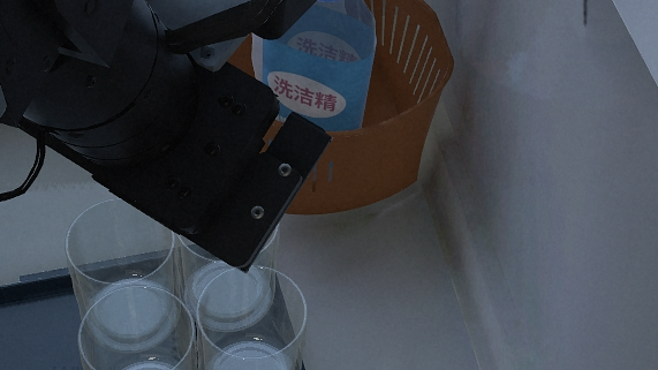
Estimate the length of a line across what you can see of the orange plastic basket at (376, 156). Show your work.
Actual size ≈ 17.6 cm
Opposite edges: (345, 210), (429, 7)
Size in pixels = √((429 − 345)² + (210 − 7)²) = 220 px
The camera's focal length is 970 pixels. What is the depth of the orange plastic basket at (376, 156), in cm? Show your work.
Depth = focal length × actual size / size in pixels = 970 × 17.6 / 220 = 77.6 cm
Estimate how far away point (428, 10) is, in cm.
76.4
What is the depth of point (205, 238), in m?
0.389
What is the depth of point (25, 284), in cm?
67.2
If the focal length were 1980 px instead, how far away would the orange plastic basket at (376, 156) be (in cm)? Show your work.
Depth = focal length × actual size / size in pixels = 1980 × 17.6 / 220 = 158.4 cm
